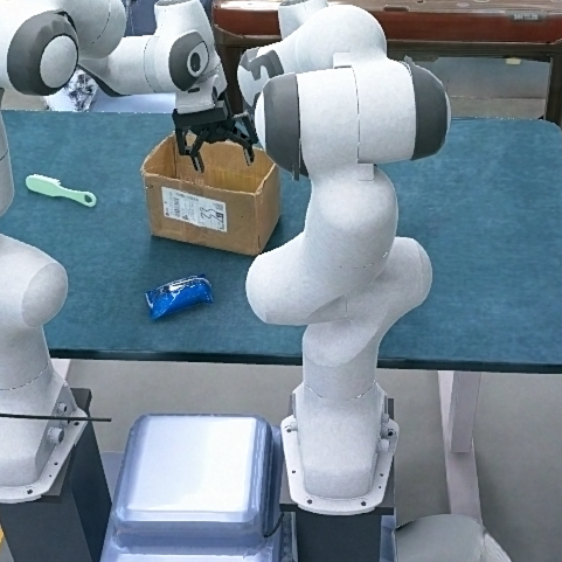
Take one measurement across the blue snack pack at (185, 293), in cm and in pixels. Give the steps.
Physical size ≈ 11.6 cm
Edges: (148, 303), (211, 287)
Size in pixels = sqrt((211 - 148)^2 + (303 - 287)^2) = 65 px
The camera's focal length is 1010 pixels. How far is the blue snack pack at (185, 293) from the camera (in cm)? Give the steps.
Depth = focal length * physical size / size in pixels = 1010 * 11.6 / 65 = 180.2 cm
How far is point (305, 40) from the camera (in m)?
1.18
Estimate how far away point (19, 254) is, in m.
1.36
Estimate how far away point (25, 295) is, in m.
1.33
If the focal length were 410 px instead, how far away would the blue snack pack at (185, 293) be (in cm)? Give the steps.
Depth = focal length * physical size / size in pixels = 410 * 11.6 / 65 = 73.2 cm
